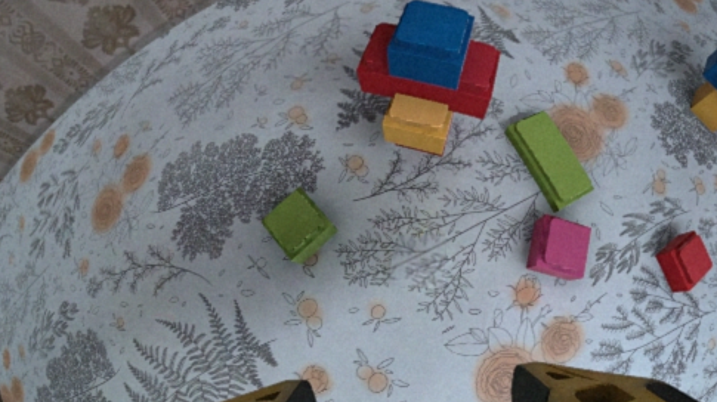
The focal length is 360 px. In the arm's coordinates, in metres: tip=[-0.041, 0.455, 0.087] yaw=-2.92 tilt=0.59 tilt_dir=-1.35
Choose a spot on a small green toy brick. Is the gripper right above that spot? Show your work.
Small green toy brick: pixel (300, 216)
Going straight down, the gripper lands at: (412, 344)
Gap right in the image ≈ -0.057 m
Gap up in the image ≈ 0.076 m
Image right, in the arm's axes = (cos(yaw), sin(yaw)) = (cos(-2.92), sin(-2.92)) = (-0.976, -0.220)
Image up, in the arm's axes = (-sin(yaw), cos(yaw)) = (0.220, -0.976)
Move = gap right · image right + gap up · image up = -0.057 · (-0.976, -0.220) + 0.076 · (0.220, -0.976) = (0.072, -0.062) m
New position = tip + move = (-0.041, 0.455) + (0.072, -0.062) = (0.031, 0.393) m
Length of the move = √(0.072² + (-0.062)²) = 0.095 m
Lined up (within 0.02 m)? 0.095 ≥ 0.02, so no
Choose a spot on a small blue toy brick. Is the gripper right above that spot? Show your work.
Small blue toy brick: pixel (433, 40)
Going straight down, the gripper lands at: (412, 344)
Gap right in the image ≈ 0.018 m
Gap up in the image ≈ 0.125 m
Image right, in the arm's axes = (cos(yaw), sin(yaw)) = (cos(-2.92), sin(-2.92)) = (-0.976, -0.220)
Image up, in the arm's axes = (-sin(yaw), cos(yaw)) = (0.220, -0.976)
Move = gap right · image right + gap up · image up = 0.018 · (-0.976, -0.220) + 0.125 · (0.220, -0.976) = (0.010, -0.126) m
New position = tip + move = (-0.041, 0.455) + (0.010, -0.126) = (-0.031, 0.329) m
Length of the move = √(0.010² + (-0.126)²) = 0.126 m
Lined up (within 0.02 m)? 0.126 ≥ 0.02, so no
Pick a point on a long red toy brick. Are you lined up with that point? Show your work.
Long red toy brick: pixel (376, 58)
Going straight down, the gripper lands at: (412, 344)
Gap right in the image ≈ -0.006 m
Gap up in the image ≈ 0.133 m
Image right, in the arm's axes = (cos(yaw), sin(yaw)) = (cos(-2.92), sin(-2.92)) = (-0.976, -0.220)
Image up, in the arm's axes = (-sin(yaw), cos(yaw)) = (0.220, -0.976)
Move = gap right · image right + gap up · image up = -0.006 · (-0.976, -0.220) + 0.133 · (0.220, -0.976) = (0.035, -0.128) m
New position = tip + move = (-0.041, 0.455) + (0.035, -0.128) = (-0.006, 0.327) m
Length of the move = √(0.035² + (-0.128)²) = 0.133 m
Lined up (within 0.02 m)? 0.133 ≥ 0.02, so no
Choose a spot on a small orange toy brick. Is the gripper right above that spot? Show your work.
Small orange toy brick: pixel (714, 116)
Going straight down, the gripper lands at: (412, 344)
Gap right in the image ≈ 0.272 m
Gap up in the image ≈ 0.152 m
Image right, in the arm's axes = (cos(yaw), sin(yaw)) = (cos(-2.92), sin(-2.92)) = (-0.976, -0.220)
Image up, in the arm's axes = (-sin(yaw), cos(yaw)) = (0.220, -0.976)
Move = gap right · image right + gap up · image up = 0.272 · (-0.976, -0.220) + 0.152 · (0.220, -0.976) = (-0.232, -0.208) m
New position = tip + move = (-0.041, 0.455) + (-0.232, -0.208) = (-0.273, 0.247) m
Length of the move = √((-0.232)² + (-0.208)²) = 0.312 m
Lined up (within 0.02 m)? 0.312 ≥ 0.02, so no
